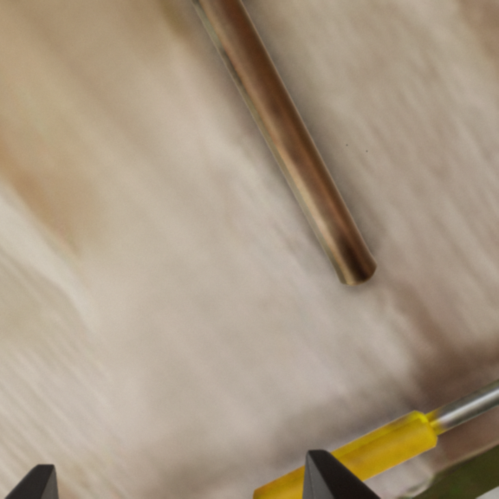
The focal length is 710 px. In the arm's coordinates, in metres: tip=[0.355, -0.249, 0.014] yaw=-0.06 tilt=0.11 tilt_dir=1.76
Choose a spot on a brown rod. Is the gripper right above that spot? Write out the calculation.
Brown rod: at (298, 165)
Spot straight below the gripper: (180, 312)
Error right in the image: about 0.026 m
Error up in the image: about 0.038 m
Image right, in the arm's axes = (cos(yaw), sin(yaw)) = (cos(-0.06), sin(-0.06)) = (0.998, -0.060)
Image up, in the arm's axes = (-sin(yaw), cos(yaw)) = (0.060, 0.998)
Move = error right * image right + error up * image up = 0.026 * (0.998, -0.060) + 0.038 * (0.060, 0.998) = (0.028, 0.036) m
Target = tip + move = (0.355, -0.249) + (0.028, 0.036) = (0.383, -0.213) m
Distance to move = sqrt(0.028^2 + 0.036^2) = 0.046 m
Lined up (within 0.02 m)? 0.046 >= 0.02, so no
